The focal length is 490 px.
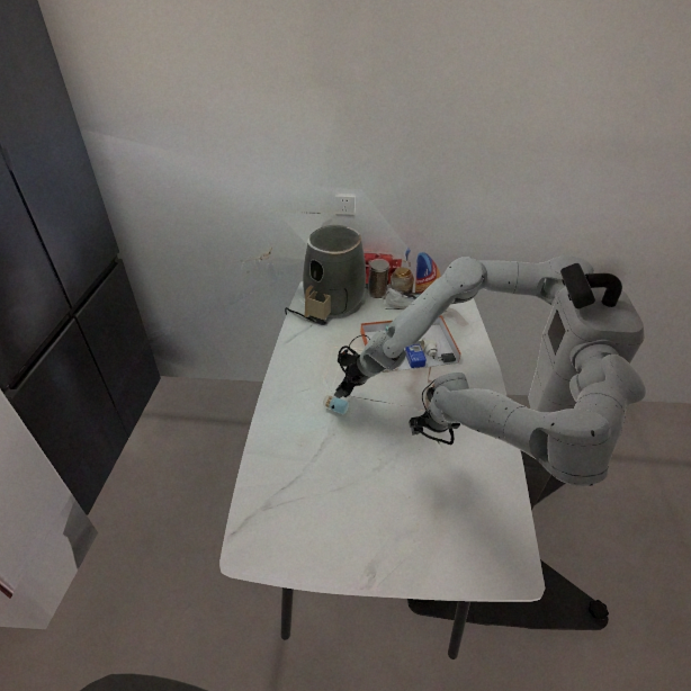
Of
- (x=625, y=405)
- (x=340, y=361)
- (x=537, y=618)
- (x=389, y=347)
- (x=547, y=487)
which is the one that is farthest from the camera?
(x=547, y=487)

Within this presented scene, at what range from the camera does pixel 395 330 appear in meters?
1.331

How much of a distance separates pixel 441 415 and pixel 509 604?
1.071 metres

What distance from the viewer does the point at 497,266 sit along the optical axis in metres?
1.377

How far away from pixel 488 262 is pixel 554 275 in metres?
0.177

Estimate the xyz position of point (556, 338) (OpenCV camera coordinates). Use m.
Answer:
(0.538, -0.019, 1.251)

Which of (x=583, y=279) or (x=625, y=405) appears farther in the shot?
(x=583, y=279)

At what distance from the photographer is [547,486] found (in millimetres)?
2176

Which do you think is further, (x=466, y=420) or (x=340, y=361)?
(x=340, y=361)

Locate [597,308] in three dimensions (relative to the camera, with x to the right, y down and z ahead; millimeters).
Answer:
(598, -88, 1167)

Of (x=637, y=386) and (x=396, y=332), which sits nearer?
(x=637, y=386)

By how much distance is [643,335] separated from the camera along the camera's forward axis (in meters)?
1.138

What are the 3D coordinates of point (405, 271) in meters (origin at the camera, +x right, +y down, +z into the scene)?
(0.246, -0.303, 2.014)

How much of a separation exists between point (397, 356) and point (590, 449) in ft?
1.930

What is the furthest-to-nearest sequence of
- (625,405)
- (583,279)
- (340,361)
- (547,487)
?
(547,487) → (340,361) → (583,279) → (625,405)

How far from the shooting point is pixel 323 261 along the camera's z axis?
1787 mm

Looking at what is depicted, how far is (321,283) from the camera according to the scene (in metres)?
1.834

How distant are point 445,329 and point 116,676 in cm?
146.5

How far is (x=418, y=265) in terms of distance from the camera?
1.925 metres

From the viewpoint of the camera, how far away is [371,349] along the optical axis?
4.389 feet

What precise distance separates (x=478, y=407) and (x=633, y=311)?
0.492 m

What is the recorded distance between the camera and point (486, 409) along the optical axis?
0.995 metres

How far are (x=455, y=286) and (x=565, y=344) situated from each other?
330 millimetres
